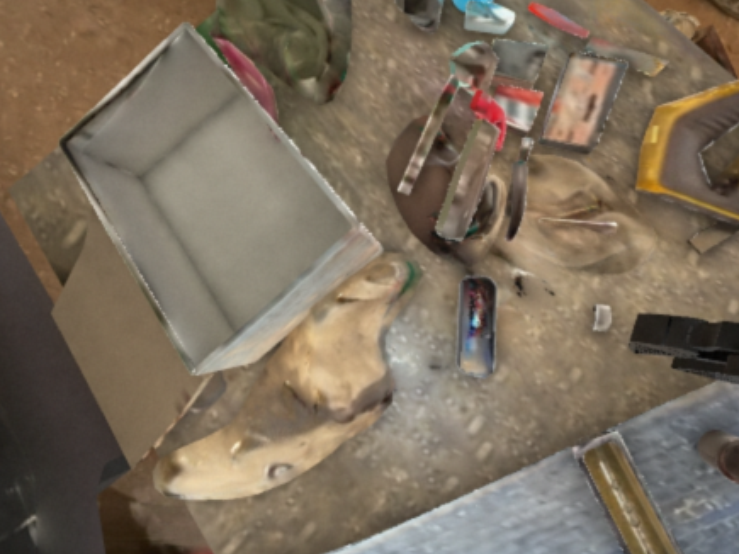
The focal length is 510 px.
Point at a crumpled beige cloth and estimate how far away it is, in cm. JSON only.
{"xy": [349, 390], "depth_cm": 55.0}
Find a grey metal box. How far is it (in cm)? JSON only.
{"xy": [270, 242], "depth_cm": 62.3}
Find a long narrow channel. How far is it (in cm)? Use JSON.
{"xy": [610, 456], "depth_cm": 45.7}
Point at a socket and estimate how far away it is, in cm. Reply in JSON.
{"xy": [734, 456], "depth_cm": 43.6}
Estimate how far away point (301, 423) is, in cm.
55.7
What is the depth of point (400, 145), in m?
0.60
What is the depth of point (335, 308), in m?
0.54
